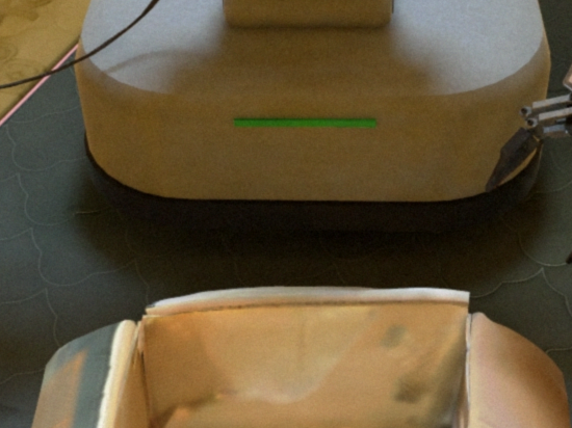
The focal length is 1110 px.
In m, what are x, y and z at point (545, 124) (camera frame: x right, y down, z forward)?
(0.215, -0.075, 0.928)

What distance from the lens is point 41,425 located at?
1.040 m

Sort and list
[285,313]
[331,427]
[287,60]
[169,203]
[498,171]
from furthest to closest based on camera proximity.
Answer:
[169,203] > [287,60] > [331,427] > [285,313] > [498,171]

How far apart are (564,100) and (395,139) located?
13.98 inches

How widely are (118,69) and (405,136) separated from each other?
0.338 m

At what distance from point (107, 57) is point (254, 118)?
19.4cm

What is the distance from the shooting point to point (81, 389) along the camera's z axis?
1017 millimetres

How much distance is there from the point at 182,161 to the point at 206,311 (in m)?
0.288

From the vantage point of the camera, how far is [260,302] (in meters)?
1.046

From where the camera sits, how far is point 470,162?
1.285 meters

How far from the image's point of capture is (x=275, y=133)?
1258 mm

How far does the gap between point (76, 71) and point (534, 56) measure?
1.776 feet

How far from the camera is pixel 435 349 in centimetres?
108.5

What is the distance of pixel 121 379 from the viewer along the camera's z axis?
1003mm

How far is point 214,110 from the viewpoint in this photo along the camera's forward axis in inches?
49.11

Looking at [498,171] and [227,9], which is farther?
[227,9]

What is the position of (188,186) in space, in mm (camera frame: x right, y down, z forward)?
(-115, -33, 1318)

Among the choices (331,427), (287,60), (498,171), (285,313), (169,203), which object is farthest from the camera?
(169,203)

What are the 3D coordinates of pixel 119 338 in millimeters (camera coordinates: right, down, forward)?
(-156, 116, 1037)

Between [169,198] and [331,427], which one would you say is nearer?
[331,427]

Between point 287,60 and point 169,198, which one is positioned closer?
point 287,60

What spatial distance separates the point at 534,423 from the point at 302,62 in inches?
19.11

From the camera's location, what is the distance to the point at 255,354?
1.094m
